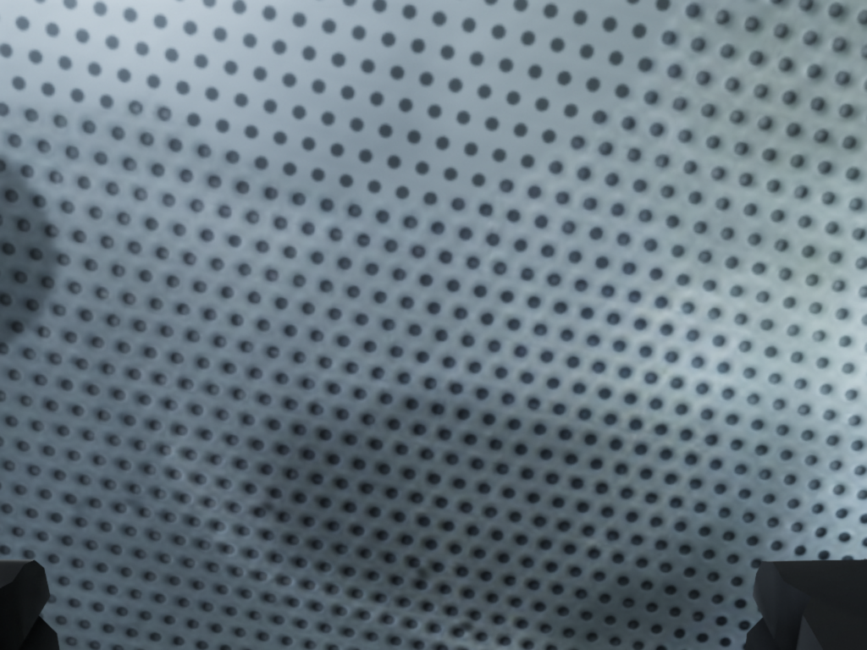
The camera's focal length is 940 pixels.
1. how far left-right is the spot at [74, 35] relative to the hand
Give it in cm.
Left: 6 cm.
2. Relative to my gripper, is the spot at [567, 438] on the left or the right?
Right.
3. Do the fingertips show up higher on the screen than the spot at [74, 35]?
No.
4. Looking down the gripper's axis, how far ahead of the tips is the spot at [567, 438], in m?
0.08 m.
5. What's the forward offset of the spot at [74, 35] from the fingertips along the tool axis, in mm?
84 mm.
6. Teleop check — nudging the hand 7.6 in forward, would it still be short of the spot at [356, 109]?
No.
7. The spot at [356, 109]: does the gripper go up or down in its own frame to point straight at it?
Up.
